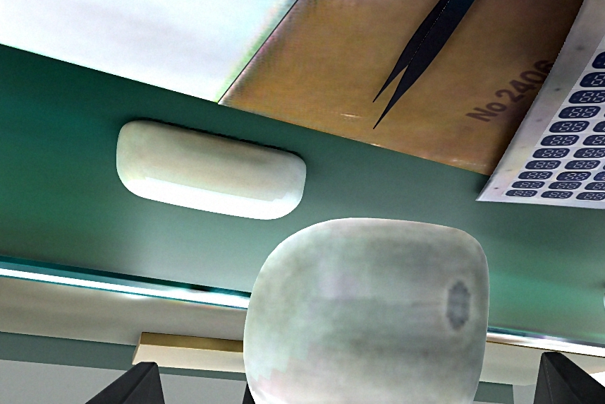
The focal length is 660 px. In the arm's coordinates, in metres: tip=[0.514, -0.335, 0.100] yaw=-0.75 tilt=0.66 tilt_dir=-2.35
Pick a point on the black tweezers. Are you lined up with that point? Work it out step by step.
Black tweezers: pixel (452, 6)
Where the gripper would land if lowered vertically: (351, 239)
Gap right in the picture ≈ 0.034 m
Gap up in the picture ≈ -0.083 m, after correcting for the viewing angle (in raw pixels, the point is above the landing spot)
Picture right, in the arm's axes = (cos(yaw), sin(yaw)) = (cos(-0.75), sin(-0.75)) = (0.732, -0.682)
Picture up, in the arm's axes = (-sin(yaw), cos(yaw)) = (0.682, 0.732)
Move = gap right × picture right + gap up × picture up = 0.034 × (0.732, -0.682) + (-0.083) × (0.682, 0.732) = (-0.032, -0.084) m
Goal = tip + move = (0.514, -0.335) + (-0.032, -0.084) = (0.482, -0.419) m
Length of the move = √((-0.032)² + (-0.084)²) = 0.090 m
Lined up (within 0.02 m)? 0.090 ≥ 0.02, so no
